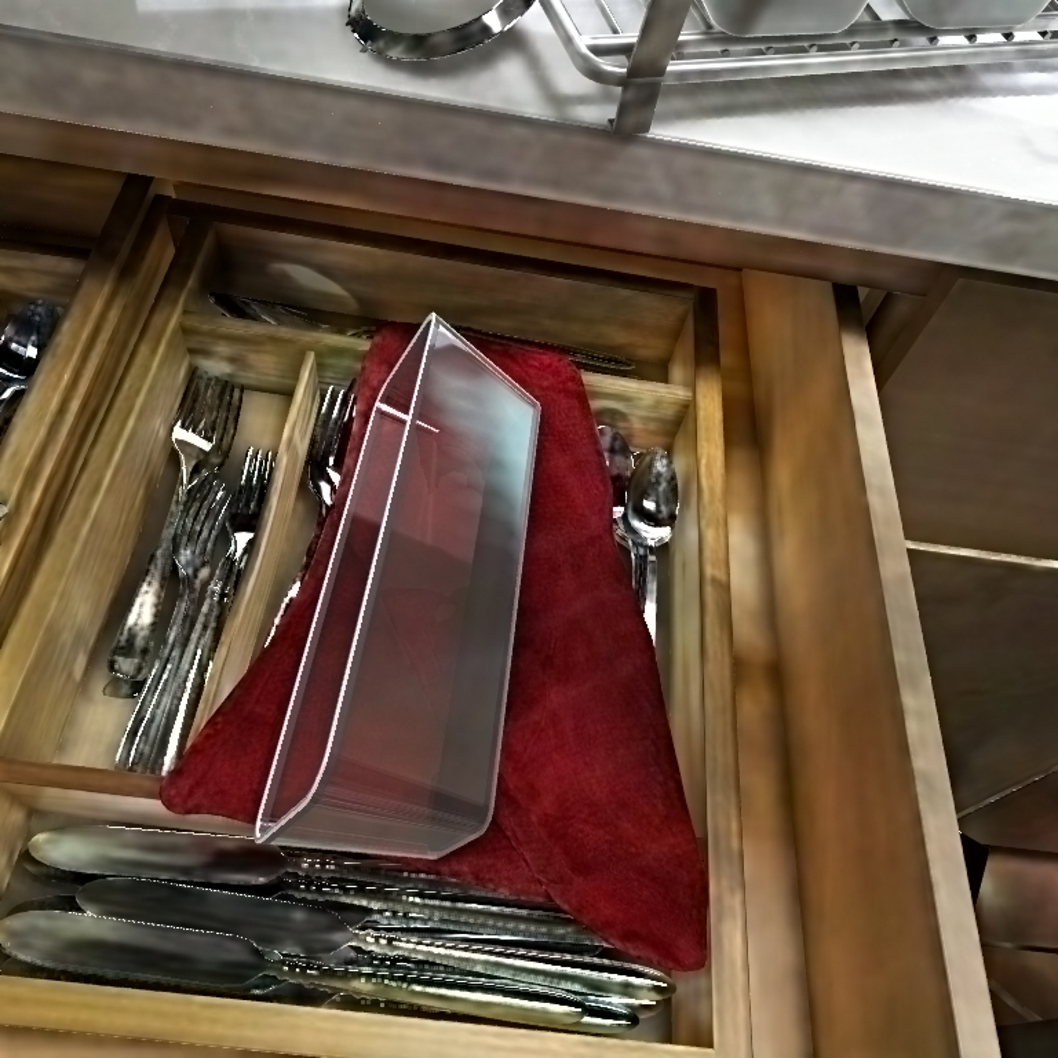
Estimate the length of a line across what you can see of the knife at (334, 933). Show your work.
Physical span ~ 22.7 cm
Edge pixels: (76, 893), (676, 988)
Span in the image = sqrt((676 - 76)**2 + (988 - 893)**2) = 607 px
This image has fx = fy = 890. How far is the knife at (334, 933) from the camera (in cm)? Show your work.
Depth = focal length * physical span / span in the image = 890 * 22.7 / 607 = 33.3 cm
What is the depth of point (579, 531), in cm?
41.9
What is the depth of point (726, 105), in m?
0.356
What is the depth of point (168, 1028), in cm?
28.3
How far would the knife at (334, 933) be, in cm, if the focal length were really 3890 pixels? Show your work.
Depth = focal length * physical span / span in the image = 3890 * 22.7 / 607 = 145.5 cm
